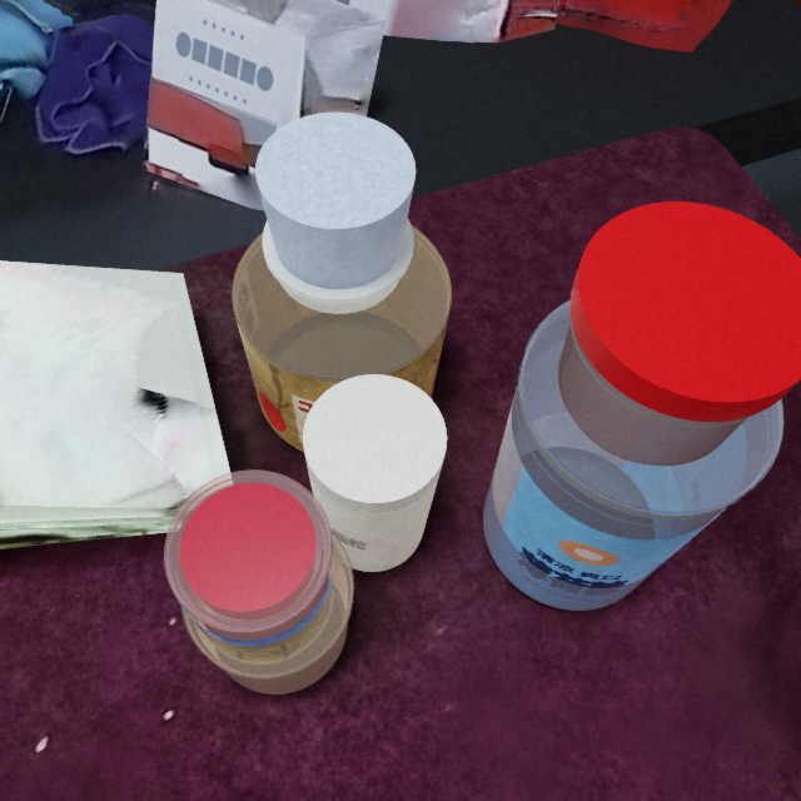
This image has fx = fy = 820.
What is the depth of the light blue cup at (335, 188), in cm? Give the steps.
Real size ≈ 8.5 cm
Edges: (335, 112), (335, 289)
Size in the image = 289 - 112 = 177 px
Depth = focal length × real size / size in the image = 820 × 8.5 / 177 = 39.4 cm
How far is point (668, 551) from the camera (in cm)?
36.7
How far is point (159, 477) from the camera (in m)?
0.410
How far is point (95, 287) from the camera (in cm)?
47.9
